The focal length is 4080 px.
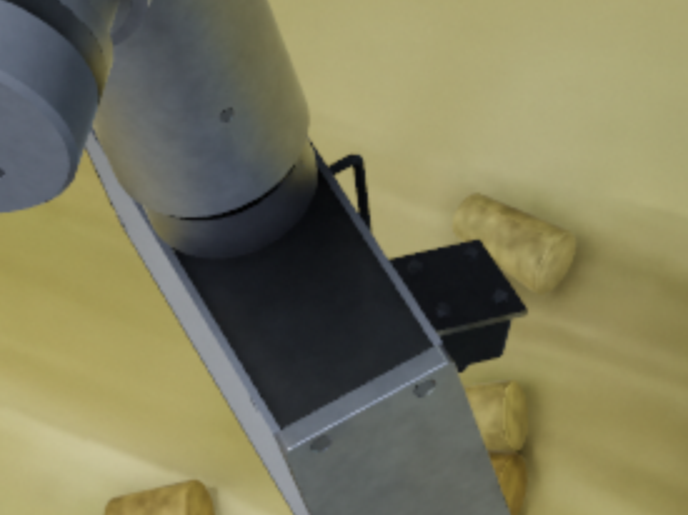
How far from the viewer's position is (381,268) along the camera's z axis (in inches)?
37.05

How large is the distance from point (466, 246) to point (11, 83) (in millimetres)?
275

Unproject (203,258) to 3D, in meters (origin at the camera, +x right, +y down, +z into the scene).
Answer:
(-0.033, 0.000, 0.955)

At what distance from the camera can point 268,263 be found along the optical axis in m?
0.949

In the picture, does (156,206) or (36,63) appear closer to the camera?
(36,63)

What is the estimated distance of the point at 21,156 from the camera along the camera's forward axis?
2.640 ft

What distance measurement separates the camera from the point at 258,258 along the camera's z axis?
95.1 centimetres

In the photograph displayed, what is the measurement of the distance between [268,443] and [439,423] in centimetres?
4.3

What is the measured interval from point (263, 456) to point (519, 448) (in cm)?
30.1

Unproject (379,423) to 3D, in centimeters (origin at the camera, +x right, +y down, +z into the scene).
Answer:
(0.8, 3.8, 92.6)

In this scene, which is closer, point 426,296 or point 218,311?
point 218,311

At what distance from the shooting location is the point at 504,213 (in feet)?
4.254

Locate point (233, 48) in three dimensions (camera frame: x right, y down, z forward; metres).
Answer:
(-0.024, -0.046, 0.899)

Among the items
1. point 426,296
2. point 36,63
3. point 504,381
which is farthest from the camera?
point 504,381

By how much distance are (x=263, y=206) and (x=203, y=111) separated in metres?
0.044

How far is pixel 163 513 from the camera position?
1308mm

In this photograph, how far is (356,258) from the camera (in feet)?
3.099

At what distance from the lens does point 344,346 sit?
3.054 feet

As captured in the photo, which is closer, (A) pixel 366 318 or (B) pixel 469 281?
(A) pixel 366 318

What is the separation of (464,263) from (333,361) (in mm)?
114

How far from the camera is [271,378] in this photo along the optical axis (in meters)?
0.930

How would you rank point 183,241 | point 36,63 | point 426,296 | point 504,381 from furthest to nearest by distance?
point 504,381
point 426,296
point 183,241
point 36,63

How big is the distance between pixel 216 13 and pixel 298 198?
76 millimetres
